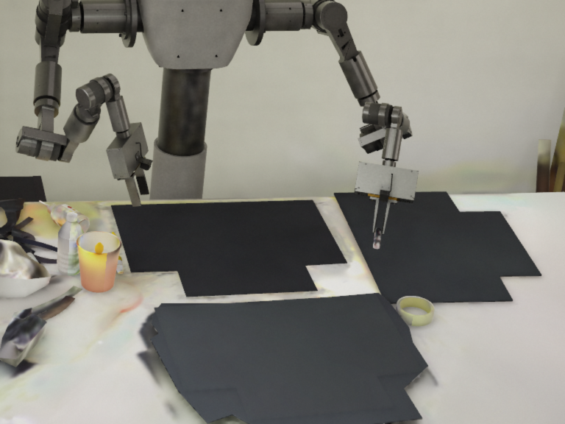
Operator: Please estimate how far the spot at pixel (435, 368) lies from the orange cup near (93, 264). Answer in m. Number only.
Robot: 0.91
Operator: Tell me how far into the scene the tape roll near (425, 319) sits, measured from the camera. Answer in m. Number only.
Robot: 4.08
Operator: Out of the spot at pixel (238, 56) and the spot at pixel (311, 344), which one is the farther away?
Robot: spot at pixel (238, 56)
